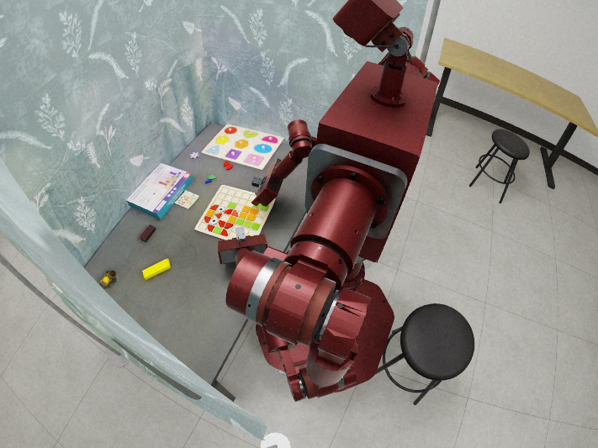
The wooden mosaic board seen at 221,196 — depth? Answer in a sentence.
It's 116.7cm away.
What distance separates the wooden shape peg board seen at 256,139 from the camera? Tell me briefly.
Estimated at 136.8cm.
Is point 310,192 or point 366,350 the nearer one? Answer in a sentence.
That would be point 310,192.
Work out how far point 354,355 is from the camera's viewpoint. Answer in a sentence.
I'd say 47.3cm.
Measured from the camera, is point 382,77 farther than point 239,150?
No.
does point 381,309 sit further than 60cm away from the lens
Yes.
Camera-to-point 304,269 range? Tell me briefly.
Depth: 39.4cm.
